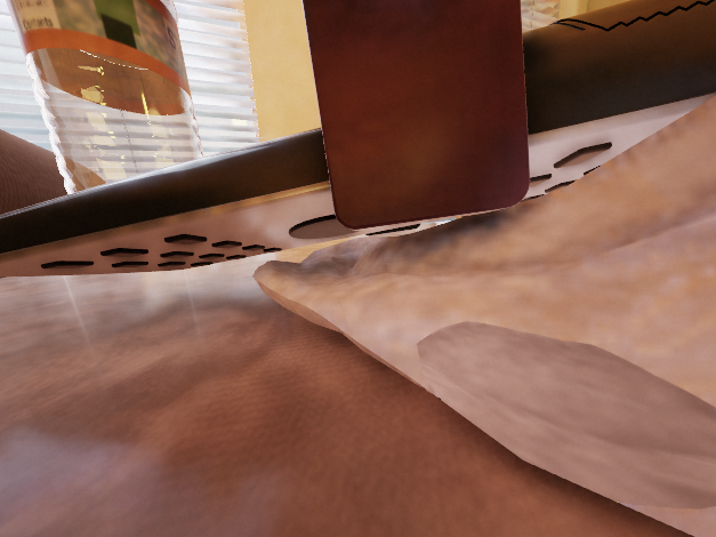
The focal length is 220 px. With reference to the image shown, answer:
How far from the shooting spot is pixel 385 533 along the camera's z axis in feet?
0.050

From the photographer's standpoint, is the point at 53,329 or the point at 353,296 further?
the point at 53,329

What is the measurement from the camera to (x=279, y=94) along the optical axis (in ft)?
1.332

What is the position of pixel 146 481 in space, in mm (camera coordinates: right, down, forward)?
(-18, 18, 19)

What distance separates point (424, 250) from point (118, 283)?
0.409 feet

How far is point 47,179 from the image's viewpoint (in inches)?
7.05

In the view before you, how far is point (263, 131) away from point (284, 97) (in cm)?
7.6

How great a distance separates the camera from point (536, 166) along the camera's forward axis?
3.7 centimetres

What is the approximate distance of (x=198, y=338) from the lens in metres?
0.043

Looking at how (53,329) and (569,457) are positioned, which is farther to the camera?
(53,329)

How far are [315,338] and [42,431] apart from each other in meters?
0.032

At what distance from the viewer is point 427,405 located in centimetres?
2.5

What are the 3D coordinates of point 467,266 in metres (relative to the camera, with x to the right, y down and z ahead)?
(0.014, 0.000, 0.028)

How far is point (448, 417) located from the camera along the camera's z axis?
23 millimetres

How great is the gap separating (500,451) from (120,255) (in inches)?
2.65

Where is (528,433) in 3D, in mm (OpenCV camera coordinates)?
(14, 13, 18)

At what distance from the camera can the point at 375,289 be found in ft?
0.082

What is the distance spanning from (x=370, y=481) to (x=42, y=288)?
0.152 m

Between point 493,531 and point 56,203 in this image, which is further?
point 56,203

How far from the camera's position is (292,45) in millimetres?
395

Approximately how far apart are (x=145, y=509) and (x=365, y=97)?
1.63 inches
